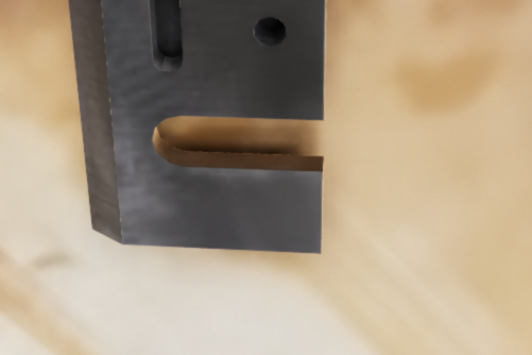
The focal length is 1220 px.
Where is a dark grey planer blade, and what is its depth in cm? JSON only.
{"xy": [207, 53], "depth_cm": 12.4}
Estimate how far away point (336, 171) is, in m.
0.139
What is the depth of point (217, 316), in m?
0.149
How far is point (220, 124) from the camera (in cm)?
13.5
